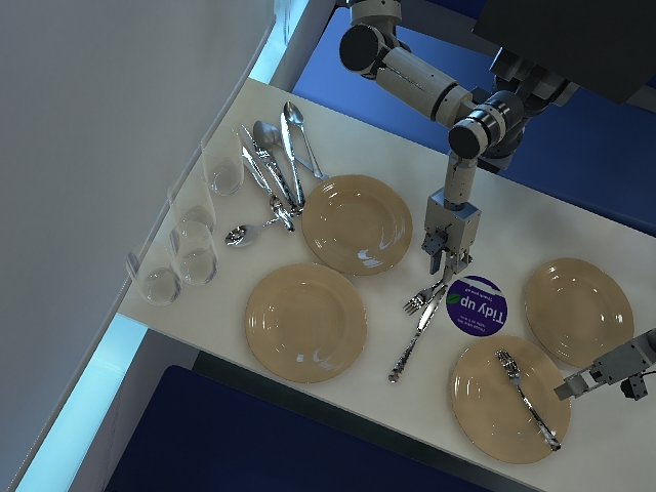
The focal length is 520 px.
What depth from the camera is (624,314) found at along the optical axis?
3.438ft

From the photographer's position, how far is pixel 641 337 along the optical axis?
0.709 meters

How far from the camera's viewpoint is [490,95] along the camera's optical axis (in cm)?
81.7

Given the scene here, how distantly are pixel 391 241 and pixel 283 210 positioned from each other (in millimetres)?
225

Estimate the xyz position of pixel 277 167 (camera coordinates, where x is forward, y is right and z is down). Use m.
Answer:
(1.076, -0.104, -0.161)

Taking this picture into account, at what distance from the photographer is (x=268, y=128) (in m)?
1.103

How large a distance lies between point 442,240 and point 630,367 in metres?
0.335

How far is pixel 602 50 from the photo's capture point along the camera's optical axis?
82.0 centimetres

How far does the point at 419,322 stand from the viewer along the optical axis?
1.006m

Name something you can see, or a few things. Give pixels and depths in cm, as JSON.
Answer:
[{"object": "steel fork", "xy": [424, 293], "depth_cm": 102.6}, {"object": "tan plate", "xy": [576, 331], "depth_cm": 103.7}, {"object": "steel knife", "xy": [273, 174], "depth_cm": 109.0}]

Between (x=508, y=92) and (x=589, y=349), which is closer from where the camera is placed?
(x=508, y=92)

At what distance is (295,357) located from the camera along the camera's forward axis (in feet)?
3.101

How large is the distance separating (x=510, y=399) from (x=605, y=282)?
326 millimetres

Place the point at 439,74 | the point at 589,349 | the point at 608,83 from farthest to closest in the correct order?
the point at 589,349 → the point at 608,83 → the point at 439,74

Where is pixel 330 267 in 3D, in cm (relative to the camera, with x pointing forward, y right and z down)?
(100.9, 0.5, 4.0)

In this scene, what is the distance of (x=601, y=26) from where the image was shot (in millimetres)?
785

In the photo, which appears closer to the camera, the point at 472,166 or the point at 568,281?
the point at 472,166

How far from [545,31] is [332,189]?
47.4cm
